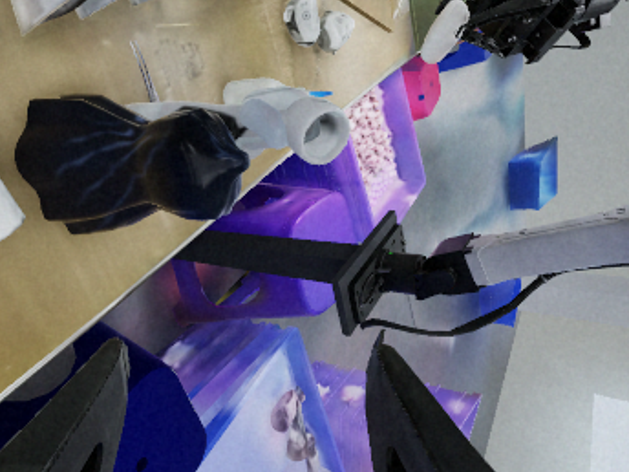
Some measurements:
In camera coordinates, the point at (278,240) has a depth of 81.4 cm.
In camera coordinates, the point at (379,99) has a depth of 153.7 cm.
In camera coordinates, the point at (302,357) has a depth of 129.9 cm.
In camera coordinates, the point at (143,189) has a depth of 24.7 cm.
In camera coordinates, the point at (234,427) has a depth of 109.1 cm.
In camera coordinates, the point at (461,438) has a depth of 7.6 cm.
